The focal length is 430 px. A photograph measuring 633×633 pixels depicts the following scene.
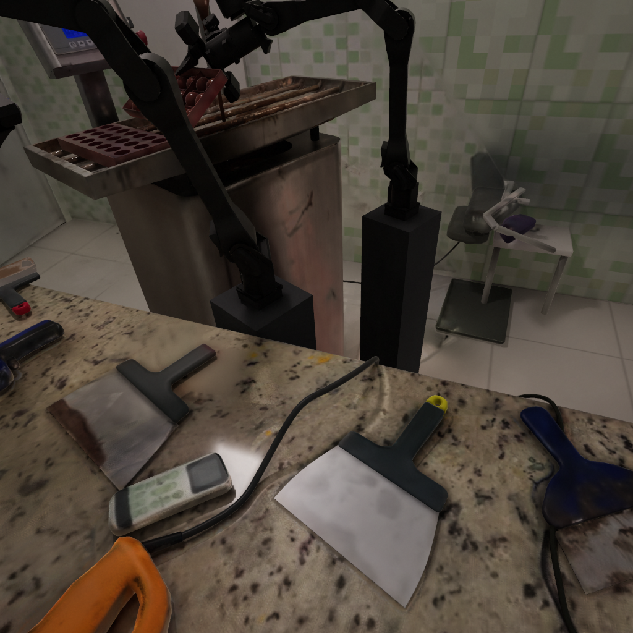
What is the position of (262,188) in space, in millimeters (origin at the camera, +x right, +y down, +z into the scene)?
(-129, -307, 1018)

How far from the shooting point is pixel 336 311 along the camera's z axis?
148.0 cm

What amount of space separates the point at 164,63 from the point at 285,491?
565 millimetres

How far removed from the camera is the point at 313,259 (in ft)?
4.165

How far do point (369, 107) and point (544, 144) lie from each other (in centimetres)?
81.6

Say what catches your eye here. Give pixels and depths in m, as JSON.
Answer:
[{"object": "orange heat gun", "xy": [108, 575], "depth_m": 0.406}, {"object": "blue infrared thermometer", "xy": [36, 337], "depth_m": 0.707}, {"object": "white remote", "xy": [160, 499], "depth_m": 0.484}, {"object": "grey handled scraper", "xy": [11, 281], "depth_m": 0.889}, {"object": "blue handled scraper", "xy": [606, 557], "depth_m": 0.426}]

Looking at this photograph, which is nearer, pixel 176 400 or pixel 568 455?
pixel 568 455

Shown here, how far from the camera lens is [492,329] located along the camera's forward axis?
207.6cm

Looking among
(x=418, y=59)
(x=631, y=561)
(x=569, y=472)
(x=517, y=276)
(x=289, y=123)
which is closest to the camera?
(x=631, y=561)

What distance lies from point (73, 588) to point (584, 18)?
220.3cm

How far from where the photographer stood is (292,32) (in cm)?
198.2

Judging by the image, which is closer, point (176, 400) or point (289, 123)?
point (176, 400)

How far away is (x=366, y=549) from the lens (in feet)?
1.461

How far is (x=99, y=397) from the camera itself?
0.626 m

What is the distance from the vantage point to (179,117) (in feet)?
1.894

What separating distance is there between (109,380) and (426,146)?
190.2 cm

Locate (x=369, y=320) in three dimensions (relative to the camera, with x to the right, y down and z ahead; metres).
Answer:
(0.155, 0.012, 1.245)

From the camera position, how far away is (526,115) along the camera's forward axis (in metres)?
1.850
